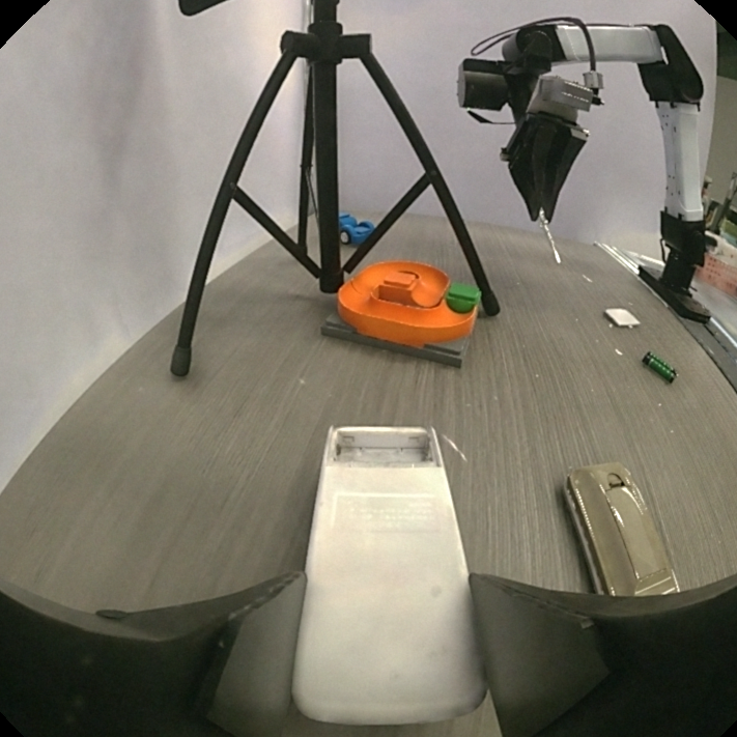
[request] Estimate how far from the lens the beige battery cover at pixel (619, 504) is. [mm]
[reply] 140mm
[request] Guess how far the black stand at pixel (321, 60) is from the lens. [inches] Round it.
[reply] 8in
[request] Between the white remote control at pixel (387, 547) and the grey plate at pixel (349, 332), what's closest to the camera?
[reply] the white remote control
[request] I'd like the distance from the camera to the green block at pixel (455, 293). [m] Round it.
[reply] 0.31m
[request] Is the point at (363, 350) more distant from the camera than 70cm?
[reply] nope
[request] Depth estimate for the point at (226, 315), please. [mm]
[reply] 346mm
